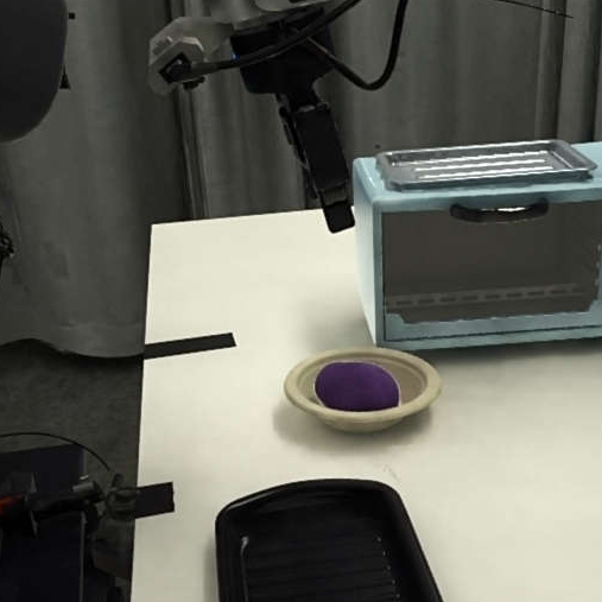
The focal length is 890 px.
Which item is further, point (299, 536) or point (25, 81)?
point (299, 536)

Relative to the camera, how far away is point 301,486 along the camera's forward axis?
750 millimetres

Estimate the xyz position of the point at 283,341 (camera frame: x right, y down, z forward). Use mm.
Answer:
(-22, 50, 1087)

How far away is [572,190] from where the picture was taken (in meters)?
0.918

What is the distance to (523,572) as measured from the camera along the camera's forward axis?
26.38 inches

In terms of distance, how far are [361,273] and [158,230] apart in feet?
1.891

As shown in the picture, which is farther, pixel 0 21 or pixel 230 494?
pixel 230 494

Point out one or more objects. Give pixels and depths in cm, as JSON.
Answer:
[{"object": "light blue toaster oven", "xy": [506, 276], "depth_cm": 95.4}, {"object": "grey tray", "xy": [536, 157], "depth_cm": 104.2}]

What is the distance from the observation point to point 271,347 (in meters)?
1.073

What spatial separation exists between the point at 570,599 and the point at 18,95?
0.616 m

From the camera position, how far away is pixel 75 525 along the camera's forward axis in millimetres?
835

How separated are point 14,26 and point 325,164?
0.530 meters

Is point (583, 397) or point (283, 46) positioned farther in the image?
point (583, 397)

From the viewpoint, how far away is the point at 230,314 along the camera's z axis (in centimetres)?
117.7

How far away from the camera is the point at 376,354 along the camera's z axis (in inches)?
37.76

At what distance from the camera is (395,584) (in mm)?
664

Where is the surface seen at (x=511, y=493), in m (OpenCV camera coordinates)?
(0.183, 0.168, 0.766)

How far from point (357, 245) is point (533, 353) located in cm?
24.6
